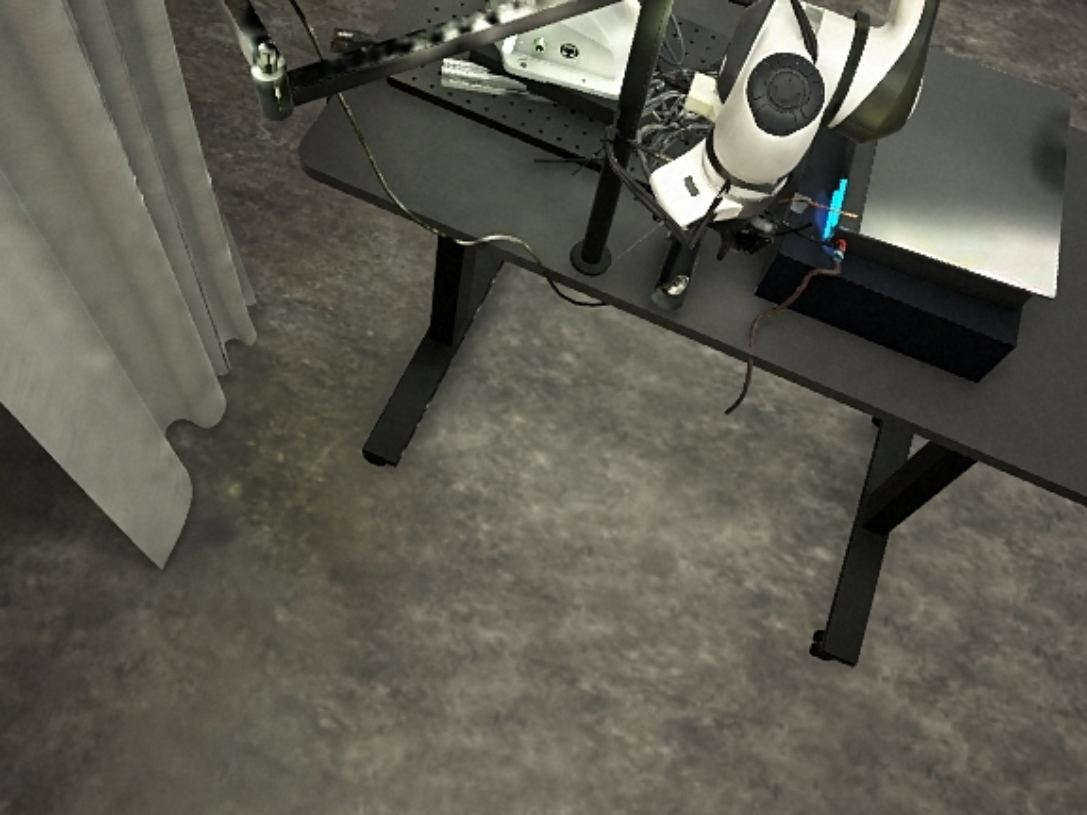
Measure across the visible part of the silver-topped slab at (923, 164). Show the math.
Actual span ≈ 27.3 cm
Edges: (847, 143), (1062, 205)
Span in the image = √((1062 - 847)² + (205 - 143)²) = 224 px
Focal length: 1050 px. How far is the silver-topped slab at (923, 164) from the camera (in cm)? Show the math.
Depth = focal length × actual span / span in the image = 1050 × 27.3 / 224 = 128.0 cm
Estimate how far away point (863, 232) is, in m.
1.207
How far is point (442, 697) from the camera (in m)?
1.858
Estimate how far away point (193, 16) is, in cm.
244.2
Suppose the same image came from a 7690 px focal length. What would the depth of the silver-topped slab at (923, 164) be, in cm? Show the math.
Depth = focal length × actual span / span in the image = 7690 × 27.3 / 224 = 937.2 cm
